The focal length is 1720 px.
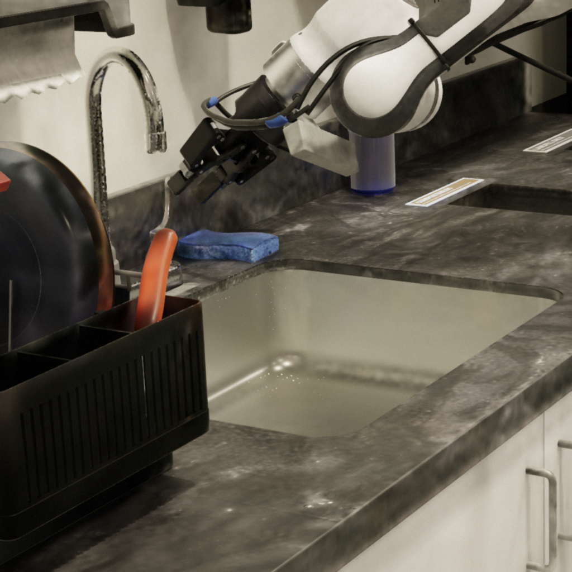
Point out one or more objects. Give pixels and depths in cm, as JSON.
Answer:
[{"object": "faucet", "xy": [150, 104], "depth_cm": 176.5}, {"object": "orange handled utensil", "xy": [155, 290], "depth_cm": 138.4}, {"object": "blue sponge", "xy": [204, 247], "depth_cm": 212.2}]

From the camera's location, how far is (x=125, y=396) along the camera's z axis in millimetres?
1296

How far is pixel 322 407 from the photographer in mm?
2015

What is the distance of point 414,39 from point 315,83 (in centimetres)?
15.9

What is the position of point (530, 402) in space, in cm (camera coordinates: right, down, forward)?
(23.2, 11.0, 162.7)

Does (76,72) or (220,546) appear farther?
(76,72)

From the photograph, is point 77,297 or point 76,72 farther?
point 76,72

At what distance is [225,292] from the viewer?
6.682ft

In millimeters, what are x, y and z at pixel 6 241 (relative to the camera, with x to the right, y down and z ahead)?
(-235, -38, 1444)

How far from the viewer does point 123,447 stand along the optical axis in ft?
4.267

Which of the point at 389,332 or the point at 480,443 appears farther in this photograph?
the point at 389,332

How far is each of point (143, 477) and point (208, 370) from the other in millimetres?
607

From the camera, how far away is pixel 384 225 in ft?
7.415

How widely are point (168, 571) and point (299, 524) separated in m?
0.122

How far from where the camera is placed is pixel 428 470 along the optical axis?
1.451 metres

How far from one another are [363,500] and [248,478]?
0.109 m

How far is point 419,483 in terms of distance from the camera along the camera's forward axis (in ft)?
4.720

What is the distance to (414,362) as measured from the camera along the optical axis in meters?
2.057
